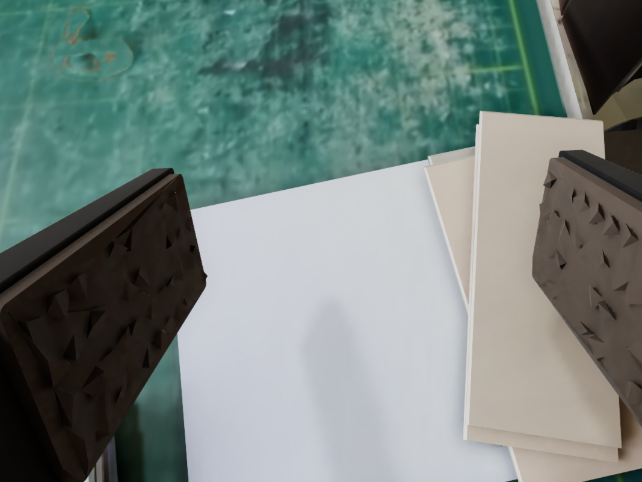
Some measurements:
The estimated depth of pixel x=95, y=384 from the camera is 2 inches.
The depth of pixel x=484, y=344 is 5 inches.
A string stretched from pixel x=345, y=426 to pixel x=553, y=438 would measure 2 inches.
The distance from the camera to pixel x=640, y=456 is 4 inches.
The direct distance between pixel x=484, y=344 and pixel x=508, y=439 works out to 1 inch.
Relative to the camera, pixel x=410, y=455 sits at a depth of 5 inches.
The actual distance between pixel x=410, y=455 and pixel x=95, y=384 is close to 4 inches.
Pixel x=508, y=439 is at a depth of 4 inches.
